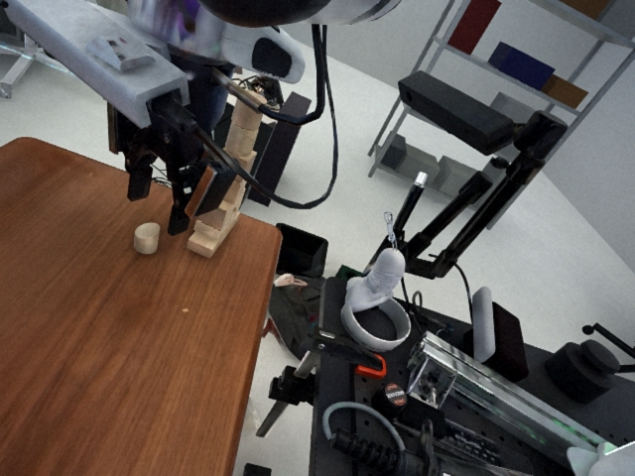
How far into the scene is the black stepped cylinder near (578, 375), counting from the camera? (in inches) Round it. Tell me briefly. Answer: Around 22 in.
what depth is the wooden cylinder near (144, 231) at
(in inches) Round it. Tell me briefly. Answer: Estimated at 16 in.
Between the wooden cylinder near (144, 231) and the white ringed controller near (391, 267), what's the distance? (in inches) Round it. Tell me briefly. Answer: Roughly 11 in in a straight line.
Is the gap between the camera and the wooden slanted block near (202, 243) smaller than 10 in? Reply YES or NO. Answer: NO
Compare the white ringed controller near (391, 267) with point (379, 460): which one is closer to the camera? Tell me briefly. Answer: Point (379, 460).
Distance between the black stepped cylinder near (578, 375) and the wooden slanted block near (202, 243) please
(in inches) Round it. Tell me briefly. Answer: Best guess: 22 in.
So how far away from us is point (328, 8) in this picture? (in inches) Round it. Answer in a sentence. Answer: Its depth is about 7 in.
